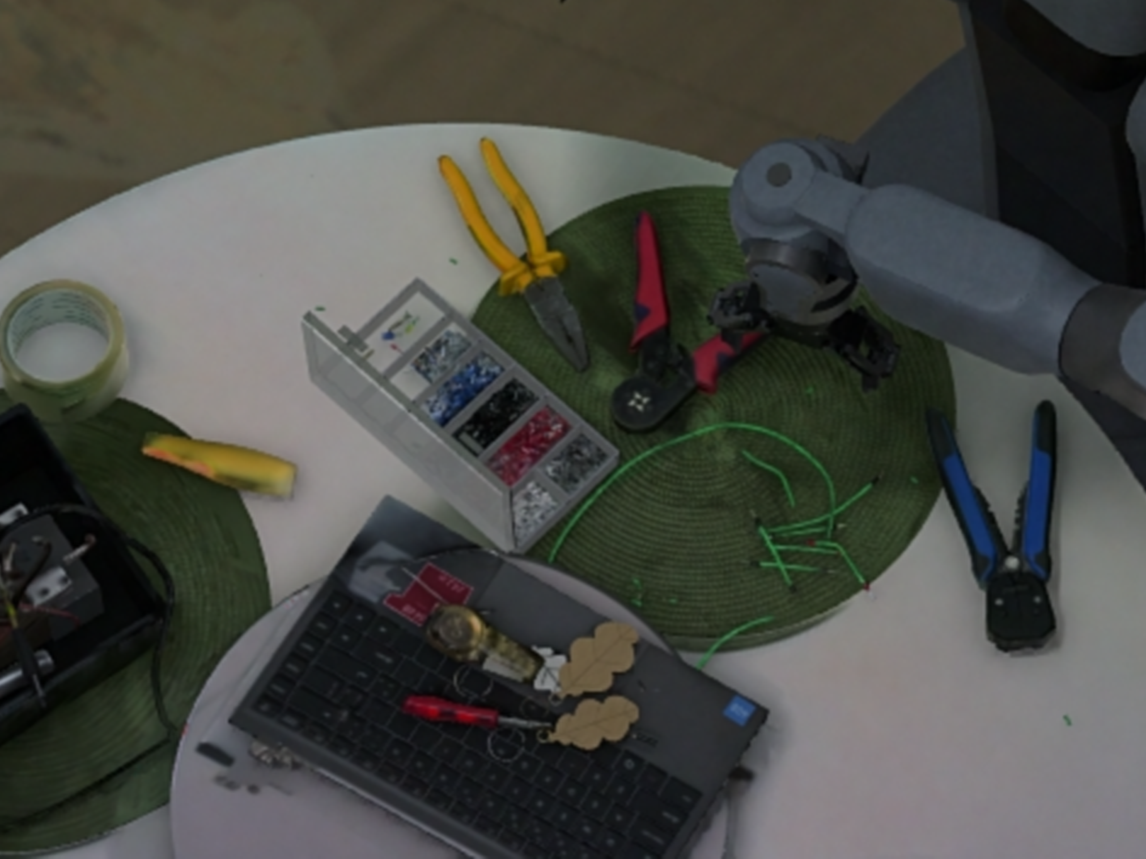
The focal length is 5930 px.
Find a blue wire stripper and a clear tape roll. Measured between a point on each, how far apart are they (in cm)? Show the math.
Blue wire stripper: at (1003, 590), depth ≈ 442.3 cm
Clear tape roll: at (61, 401), depth ≈ 446.8 cm
Gap across the image ≈ 72.1 cm
Depth gap = 446.8 − 442.3 = 4.5 cm
Straight-line distance = √(gap across the image² + depth gap²) = √(72.1² + 4.5²) = 72.2 cm
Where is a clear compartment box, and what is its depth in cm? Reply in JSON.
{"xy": [440, 462], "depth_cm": 438.9}
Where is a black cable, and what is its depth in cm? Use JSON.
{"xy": [27, 668], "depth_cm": 429.0}
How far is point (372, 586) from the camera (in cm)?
439.5
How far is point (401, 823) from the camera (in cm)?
432.6
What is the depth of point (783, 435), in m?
4.509
